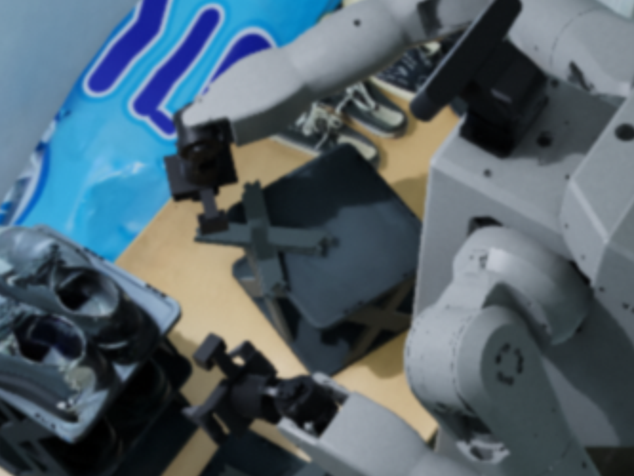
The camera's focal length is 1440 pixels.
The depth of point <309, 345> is 2.33 meters.
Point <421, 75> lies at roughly 2.55 meters from the camera.
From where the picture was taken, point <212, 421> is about 1.94 meters away.
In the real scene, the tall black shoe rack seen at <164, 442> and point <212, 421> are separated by 0.32 meters, point to point.
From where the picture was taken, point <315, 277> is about 2.21 meters away.
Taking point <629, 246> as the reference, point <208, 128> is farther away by 0.59 meters.
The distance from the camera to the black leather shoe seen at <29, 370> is 1.87 meters.
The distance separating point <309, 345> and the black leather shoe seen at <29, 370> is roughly 0.59 meters.
